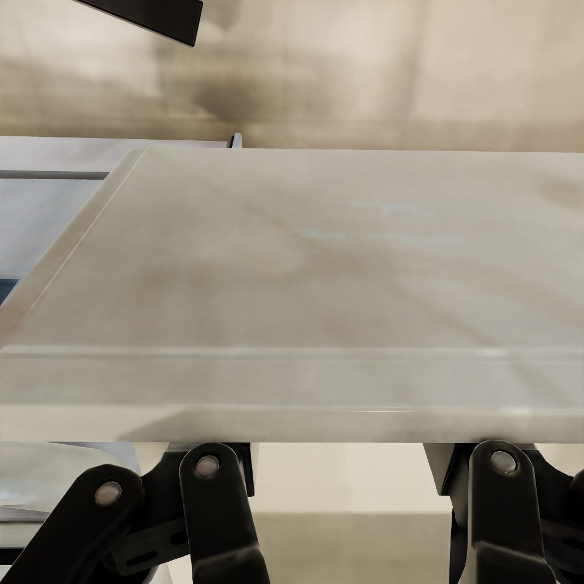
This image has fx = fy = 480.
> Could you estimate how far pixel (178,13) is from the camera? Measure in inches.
27.0
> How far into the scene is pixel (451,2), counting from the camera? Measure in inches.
31.0
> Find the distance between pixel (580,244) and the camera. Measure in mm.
141
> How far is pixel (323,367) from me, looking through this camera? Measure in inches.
3.9
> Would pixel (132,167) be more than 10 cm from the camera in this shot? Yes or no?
Yes.
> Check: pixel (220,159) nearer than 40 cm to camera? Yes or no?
Yes.
